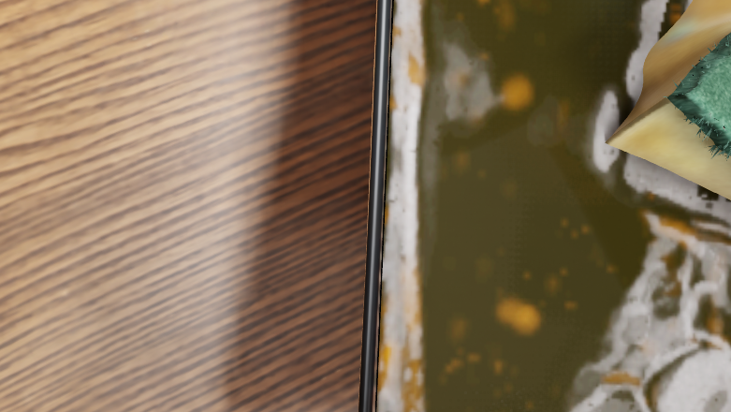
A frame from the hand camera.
Input: What is the depth value of the point at column 477, row 266? (Unit: m) A rough figure will do. Return JSON.
Output: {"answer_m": 0.12}
Input: please estimate depth for the point at column 696, row 159
(Unit: m) A rough figure will do. Return JSON.
Output: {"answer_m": 0.12}
Input: Work out how far the point at column 660, row 239 is from the camera's viewpoint. (Unit: m) A rough figure will do. Return JSON.
Output: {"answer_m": 0.12}
Input: The point at column 138, row 59 vs the point at column 606, row 223, which is nearer the lens? Return JSON.
Output: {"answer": "point at column 606, row 223"}
